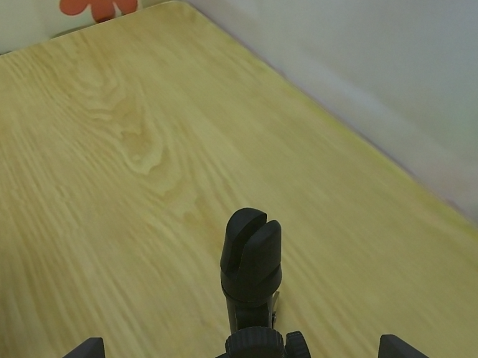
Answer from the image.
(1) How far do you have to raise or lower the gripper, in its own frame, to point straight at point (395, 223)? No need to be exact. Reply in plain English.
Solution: The gripper's vertical error to point (395, 223), expressed in its own frame, is 4 inches down.
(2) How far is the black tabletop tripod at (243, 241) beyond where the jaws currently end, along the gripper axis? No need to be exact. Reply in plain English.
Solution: That'd be 3 inches.
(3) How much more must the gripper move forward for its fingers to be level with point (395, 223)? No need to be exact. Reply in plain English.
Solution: 11 inches ahead.
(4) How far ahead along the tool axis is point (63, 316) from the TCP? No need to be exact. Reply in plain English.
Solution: 9 inches forward.
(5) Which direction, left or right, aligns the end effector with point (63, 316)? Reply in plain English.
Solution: My answer: left.
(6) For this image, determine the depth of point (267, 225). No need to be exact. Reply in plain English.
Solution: About 7 inches from the camera.
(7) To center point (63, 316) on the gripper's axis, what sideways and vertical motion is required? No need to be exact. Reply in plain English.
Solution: The gripper should go 5 inches left and 6 inches down.
